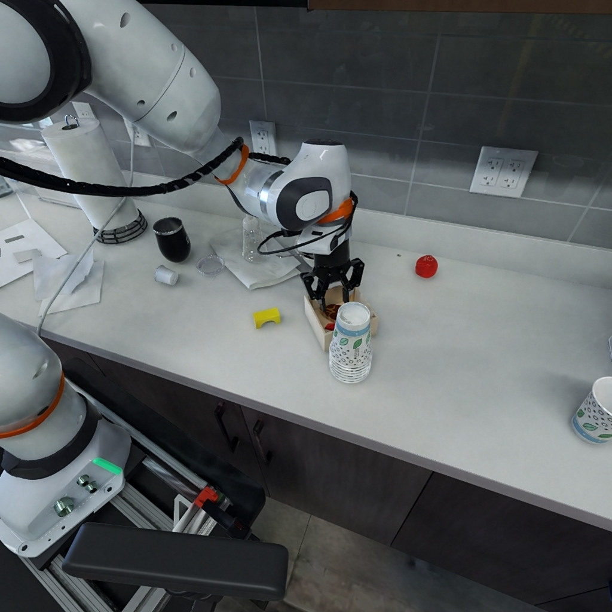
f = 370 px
Checking: how far is the point at (93, 37) from the black tumbler @ (168, 242)? No need to be exact.
69 cm
What is the distance between the camera and the black tumbler @ (168, 242)? No need to be exact.
101 cm
How far are the clear lid @ (207, 266) and the point at (159, 476) from each other? No need to be exact.
58 cm
Going by depth from the camera, is the point at (93, 37) the nearer one relative to the clear lid @ (207, 266)? True or false?
true
